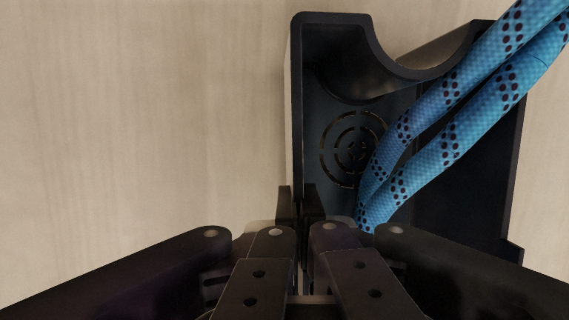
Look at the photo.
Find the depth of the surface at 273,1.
Roughly 16 centimeters
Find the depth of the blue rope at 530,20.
Roughly 10 centimeters
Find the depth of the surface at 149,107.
Roughly 16 centimeters
